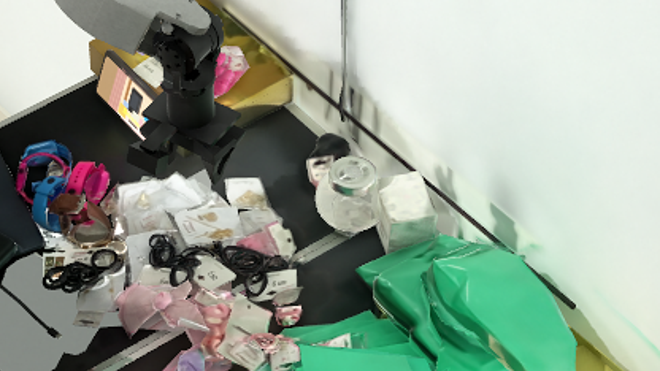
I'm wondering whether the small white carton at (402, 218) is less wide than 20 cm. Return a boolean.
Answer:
True
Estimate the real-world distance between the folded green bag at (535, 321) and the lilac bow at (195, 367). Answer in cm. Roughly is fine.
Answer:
41 cm
